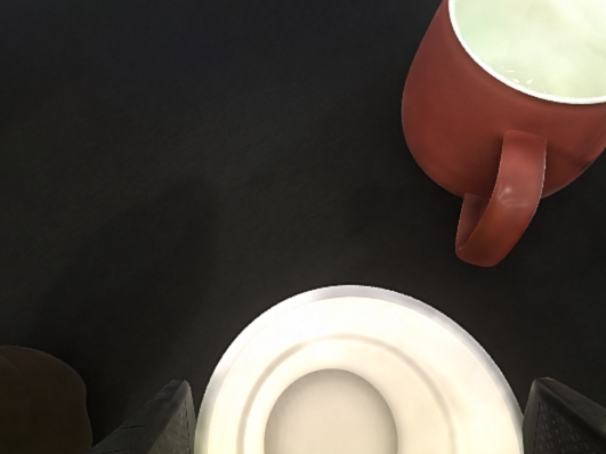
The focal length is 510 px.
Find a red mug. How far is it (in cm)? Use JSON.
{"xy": [536, 50], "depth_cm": 25.6}
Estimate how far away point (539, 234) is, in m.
0.242
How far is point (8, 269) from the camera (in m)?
0.234
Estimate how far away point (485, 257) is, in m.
0.198
